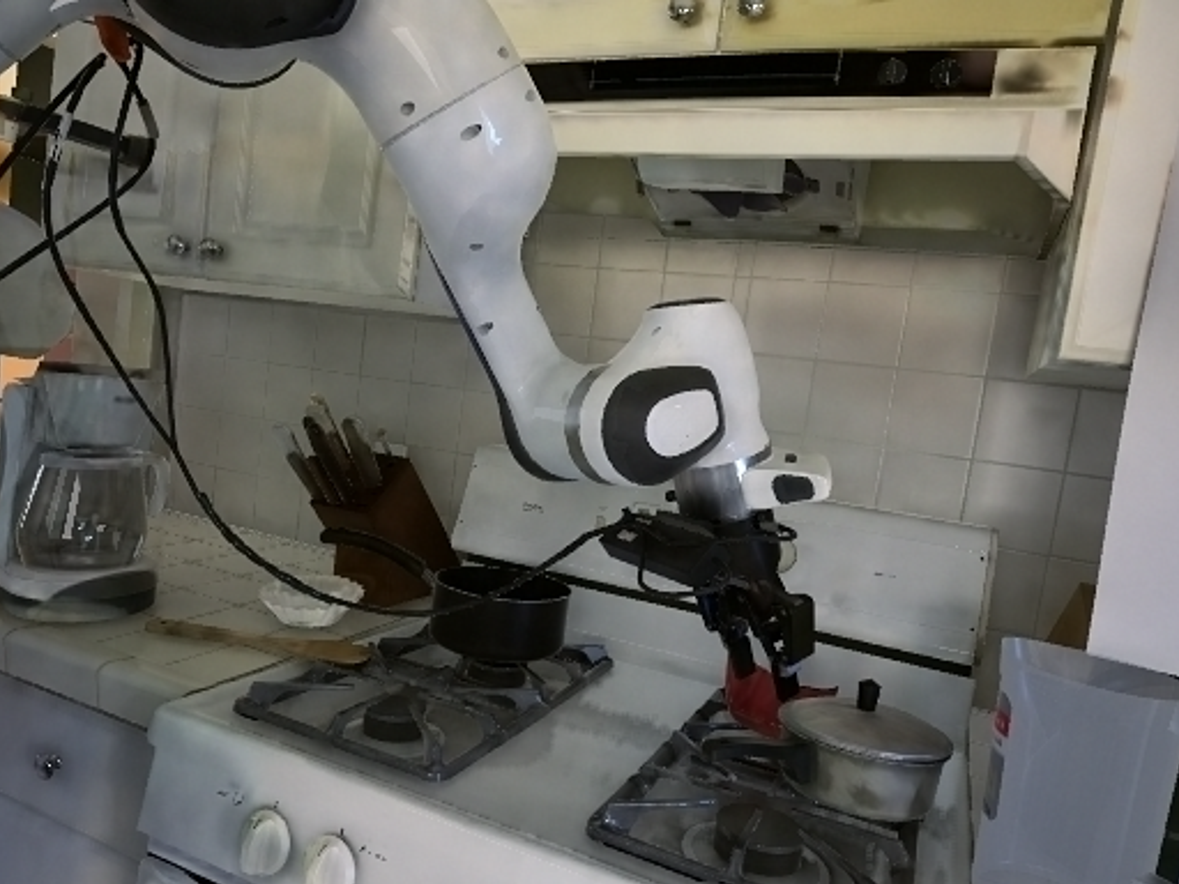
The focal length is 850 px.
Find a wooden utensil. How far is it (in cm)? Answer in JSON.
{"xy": [335, 654], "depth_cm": 103.9}
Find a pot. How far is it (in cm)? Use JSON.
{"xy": [827, 783], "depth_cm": 76.8}
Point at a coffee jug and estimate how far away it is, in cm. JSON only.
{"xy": [70, 521], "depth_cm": 105.0}
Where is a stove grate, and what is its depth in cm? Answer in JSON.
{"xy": [579, 652], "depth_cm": 120.8}
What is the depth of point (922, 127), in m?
0.723
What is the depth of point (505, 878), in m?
0.683
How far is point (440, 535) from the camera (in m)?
1.364
